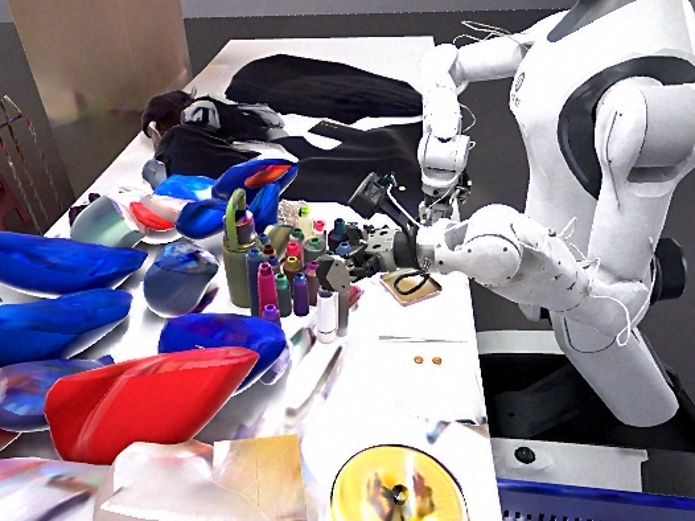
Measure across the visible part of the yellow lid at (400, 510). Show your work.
True span: about 18.8 cm
Edge pixels: (332, 510), (467, 510)
Span in the image = 467 - 332 = 135 px
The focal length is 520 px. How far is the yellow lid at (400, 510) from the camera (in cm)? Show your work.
Distance = focal length * true span / span in the image = 520 * 18.8 / 135 = 72.4 cm
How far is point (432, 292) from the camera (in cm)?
123.1
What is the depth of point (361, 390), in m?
1.018
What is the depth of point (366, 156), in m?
1.775
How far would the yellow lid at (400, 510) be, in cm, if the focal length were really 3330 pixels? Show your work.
Distance = focal length * true span / span in the image = 3330 * 18.8 / 135 = 463.7 cm
